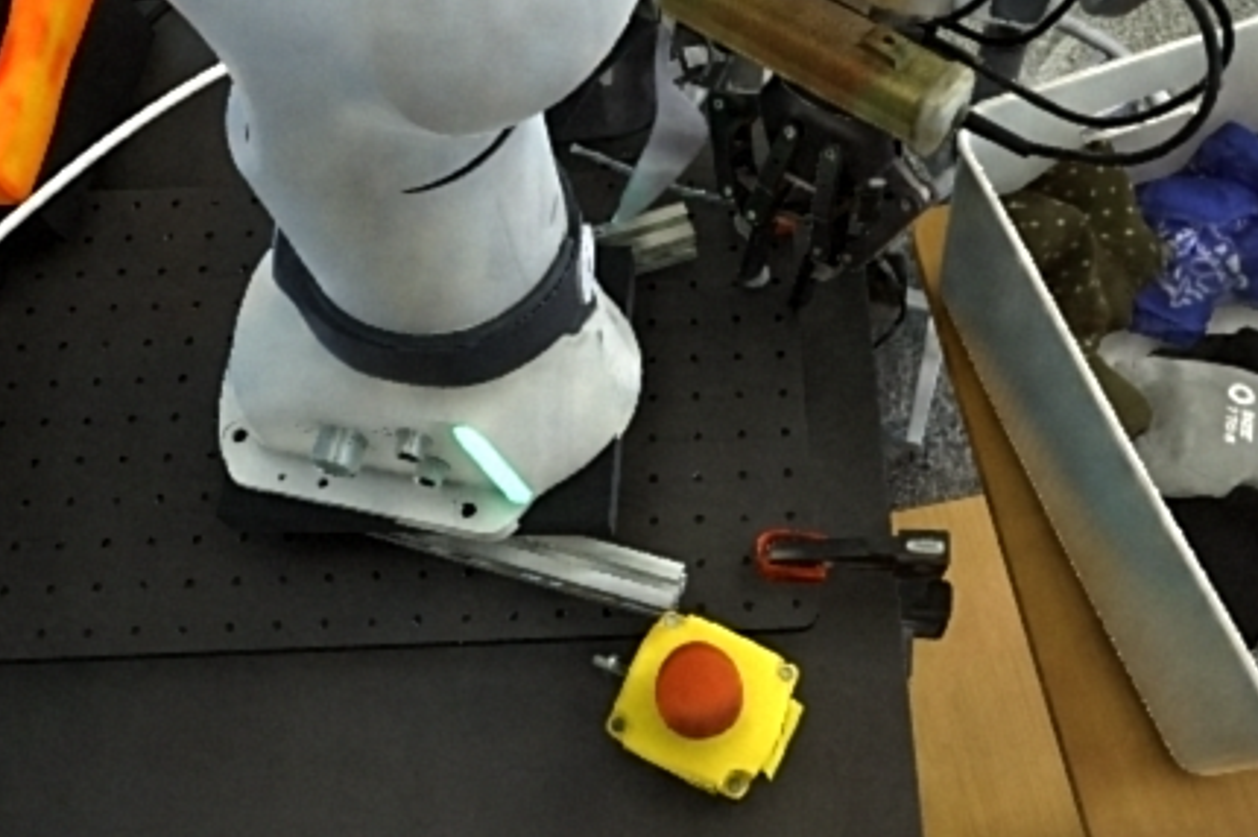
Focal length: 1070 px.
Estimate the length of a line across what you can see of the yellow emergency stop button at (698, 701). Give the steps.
Actual span ≈ 10.3 cm
Endpoints: (608, 656), (786, 745)
Apparent span = √((786 - 608)² + (745 - 656)²) = 199 px
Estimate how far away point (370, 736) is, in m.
0.563
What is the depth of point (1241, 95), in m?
0.682
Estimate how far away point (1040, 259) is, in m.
0.655
